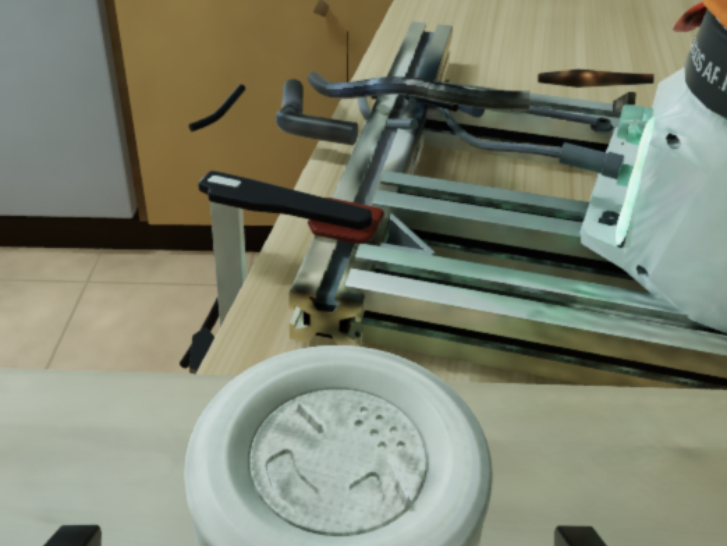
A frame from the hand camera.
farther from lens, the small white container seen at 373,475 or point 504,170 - point 504,170
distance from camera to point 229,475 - 5.0 inches
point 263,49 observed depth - 60.3 inches
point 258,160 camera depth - 66.6 inches
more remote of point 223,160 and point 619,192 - point 223,160
